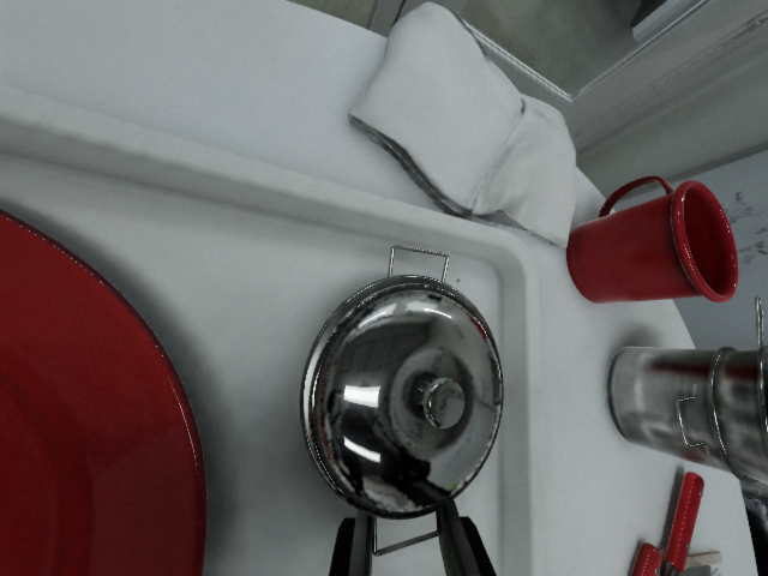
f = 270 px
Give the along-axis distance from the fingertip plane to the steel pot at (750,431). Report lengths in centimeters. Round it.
Roughly 5cm
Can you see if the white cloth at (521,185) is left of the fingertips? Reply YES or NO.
NO
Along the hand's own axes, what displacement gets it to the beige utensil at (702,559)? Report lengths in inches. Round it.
12in right, 6in down, 6in forward
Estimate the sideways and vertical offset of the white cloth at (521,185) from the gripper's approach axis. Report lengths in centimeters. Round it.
9cm right, 18cm up
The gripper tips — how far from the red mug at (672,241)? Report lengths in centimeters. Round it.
Roughly 24cm
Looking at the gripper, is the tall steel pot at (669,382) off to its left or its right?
Right
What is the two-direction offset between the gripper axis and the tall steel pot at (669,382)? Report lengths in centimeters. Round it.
21cm right, 3cm up
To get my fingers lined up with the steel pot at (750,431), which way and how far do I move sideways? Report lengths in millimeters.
226mm right
